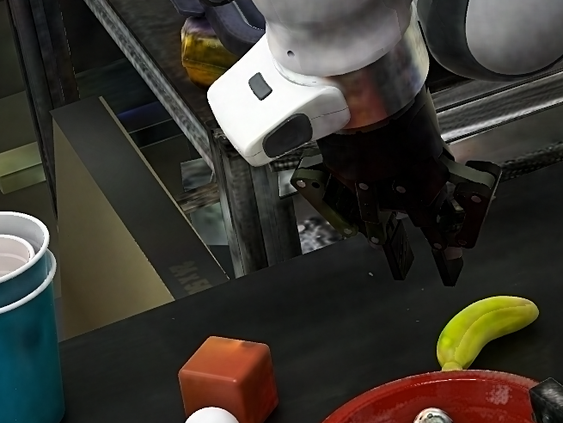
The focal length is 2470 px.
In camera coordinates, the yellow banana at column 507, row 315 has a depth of 1.66m.
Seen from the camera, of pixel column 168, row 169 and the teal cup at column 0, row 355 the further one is pixel column 168, row 169.
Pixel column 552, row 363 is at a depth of 1.64m.
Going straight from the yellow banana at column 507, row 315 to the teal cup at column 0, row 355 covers 0.34m.
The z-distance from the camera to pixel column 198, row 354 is 1.63m.
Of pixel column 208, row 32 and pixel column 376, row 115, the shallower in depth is pixel column 376, row 115.
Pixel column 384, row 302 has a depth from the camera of 1.74m.
